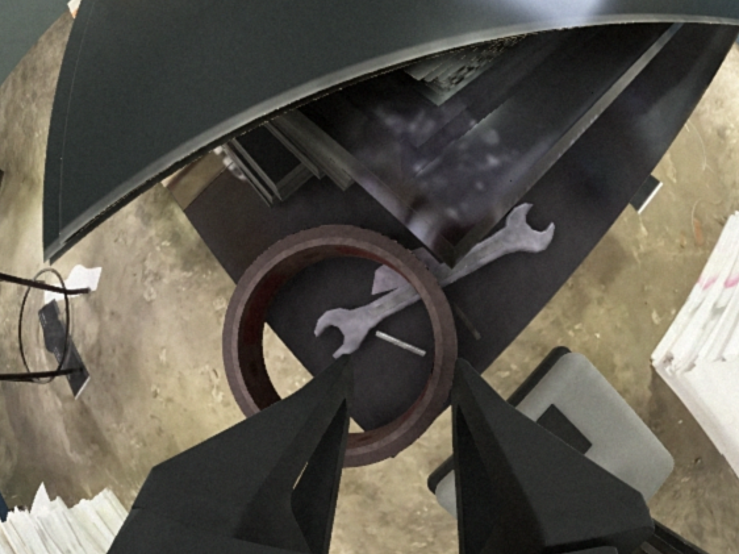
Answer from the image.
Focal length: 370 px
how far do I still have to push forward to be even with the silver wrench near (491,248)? 6.1 centimetres.
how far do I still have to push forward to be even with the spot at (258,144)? 5.8 centimetres.
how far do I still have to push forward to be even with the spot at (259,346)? 3.4 centimetres.
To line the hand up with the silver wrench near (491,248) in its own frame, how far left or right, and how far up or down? Right: 3.7 centimetres, up: 1.9 centimetres.
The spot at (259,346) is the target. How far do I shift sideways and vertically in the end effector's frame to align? Left: 6.7 centimetres, down: 1.9 centimetres.
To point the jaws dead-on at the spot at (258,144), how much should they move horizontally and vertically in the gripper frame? Left: 6.3 centimetres, up: 6.7 centimetres.
